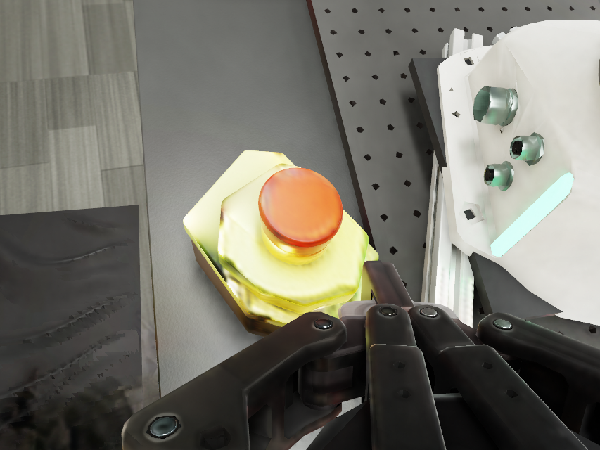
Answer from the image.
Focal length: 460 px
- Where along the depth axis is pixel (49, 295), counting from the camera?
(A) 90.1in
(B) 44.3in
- B
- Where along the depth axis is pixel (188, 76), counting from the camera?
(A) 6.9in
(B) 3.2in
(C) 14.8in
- C
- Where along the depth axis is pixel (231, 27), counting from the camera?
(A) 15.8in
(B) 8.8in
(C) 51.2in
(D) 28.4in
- A
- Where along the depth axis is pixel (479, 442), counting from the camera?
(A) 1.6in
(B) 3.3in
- B
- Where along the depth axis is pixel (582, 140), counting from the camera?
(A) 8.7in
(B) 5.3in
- A
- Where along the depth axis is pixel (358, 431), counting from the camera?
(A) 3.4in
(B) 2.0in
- A
